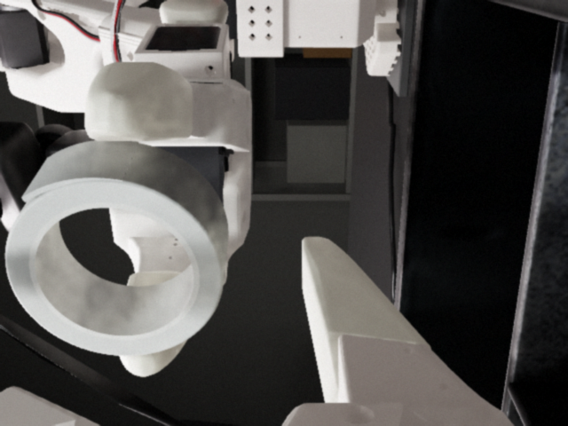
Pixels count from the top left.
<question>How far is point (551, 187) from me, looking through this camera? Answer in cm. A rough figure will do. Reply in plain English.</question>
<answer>That's 13 centimeters.</answer>
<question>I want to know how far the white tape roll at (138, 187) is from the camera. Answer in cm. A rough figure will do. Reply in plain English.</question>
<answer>The depth is 14 centimeters.</answer>
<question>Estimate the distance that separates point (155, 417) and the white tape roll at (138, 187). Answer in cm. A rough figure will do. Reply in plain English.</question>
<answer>That's roughly 11 centimeters.</answer>
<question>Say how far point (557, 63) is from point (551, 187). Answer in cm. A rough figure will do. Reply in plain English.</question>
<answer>Roughly 2 centimeters in a straight line.</answer>
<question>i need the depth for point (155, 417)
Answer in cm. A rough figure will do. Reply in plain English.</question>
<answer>Depth: 22 centimeters.</answer>
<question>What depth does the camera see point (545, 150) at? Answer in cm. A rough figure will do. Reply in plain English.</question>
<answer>Looks like 13 centimeters.</answer>
